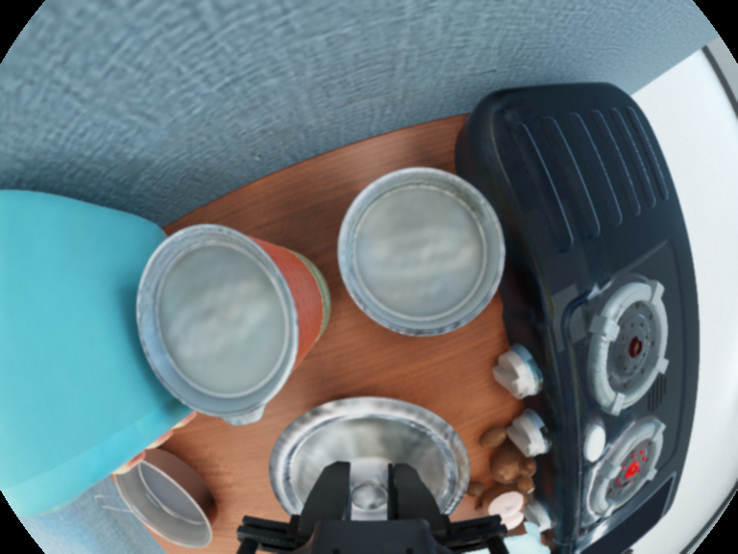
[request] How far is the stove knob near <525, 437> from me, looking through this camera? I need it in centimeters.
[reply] 14.6 cm
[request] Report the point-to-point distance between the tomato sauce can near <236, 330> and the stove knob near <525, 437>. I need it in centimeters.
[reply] 17.2 cm
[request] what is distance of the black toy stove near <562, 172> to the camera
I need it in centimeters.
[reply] 12.5 cm
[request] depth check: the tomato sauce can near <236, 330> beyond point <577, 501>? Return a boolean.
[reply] false
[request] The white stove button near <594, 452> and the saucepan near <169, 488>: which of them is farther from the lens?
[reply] the saucepan
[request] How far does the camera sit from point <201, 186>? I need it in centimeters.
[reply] 15.4 cm
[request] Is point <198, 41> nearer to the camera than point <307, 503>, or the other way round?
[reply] point <198, 41>
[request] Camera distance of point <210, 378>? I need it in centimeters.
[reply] 9.2 cm
